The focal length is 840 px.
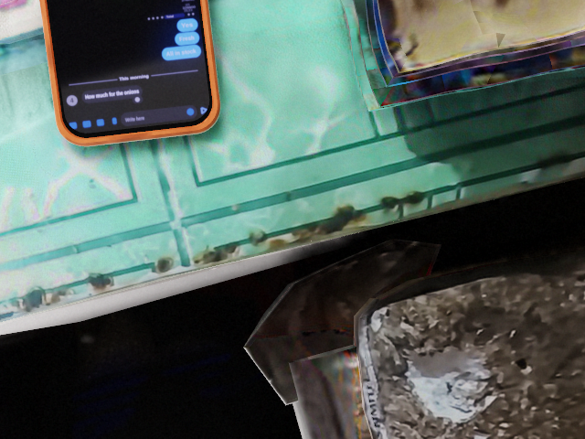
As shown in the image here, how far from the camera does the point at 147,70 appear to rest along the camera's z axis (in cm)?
39.1

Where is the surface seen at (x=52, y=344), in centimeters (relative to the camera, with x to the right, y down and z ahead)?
(-33.1, 17.2, 115.5)

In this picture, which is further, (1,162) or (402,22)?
(1,162)

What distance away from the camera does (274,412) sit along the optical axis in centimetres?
115.3

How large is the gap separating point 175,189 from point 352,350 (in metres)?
0.155

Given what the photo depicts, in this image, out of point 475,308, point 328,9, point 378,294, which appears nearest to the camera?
point 328,9

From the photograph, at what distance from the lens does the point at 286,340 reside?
51.0cm

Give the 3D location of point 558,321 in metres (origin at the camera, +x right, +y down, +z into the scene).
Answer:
(0.140, 0.054, 0.443)

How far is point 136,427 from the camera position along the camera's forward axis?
45.21 inches

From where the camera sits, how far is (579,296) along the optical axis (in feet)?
1.454

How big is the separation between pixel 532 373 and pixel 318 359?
0.120m

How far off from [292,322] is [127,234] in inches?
5.78

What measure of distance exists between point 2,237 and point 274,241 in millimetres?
130

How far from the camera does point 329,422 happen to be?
487 millimetres

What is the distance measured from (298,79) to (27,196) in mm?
142

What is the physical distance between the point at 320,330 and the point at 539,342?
132mm

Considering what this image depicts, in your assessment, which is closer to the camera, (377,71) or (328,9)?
(377,71)

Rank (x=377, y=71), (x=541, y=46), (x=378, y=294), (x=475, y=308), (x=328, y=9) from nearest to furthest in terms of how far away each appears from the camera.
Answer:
(x=541, y=46) → (x=377, y=71) → (x=328, y=9) → (x=475, y=308) → (x=378, y=294)

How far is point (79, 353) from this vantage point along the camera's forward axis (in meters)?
1.155

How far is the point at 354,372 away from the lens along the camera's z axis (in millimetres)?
488

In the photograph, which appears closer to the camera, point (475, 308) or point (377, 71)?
point (377, 71)

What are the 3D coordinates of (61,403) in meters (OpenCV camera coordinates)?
(-0.317, 0.253, 1.149)

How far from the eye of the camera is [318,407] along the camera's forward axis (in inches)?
19.28
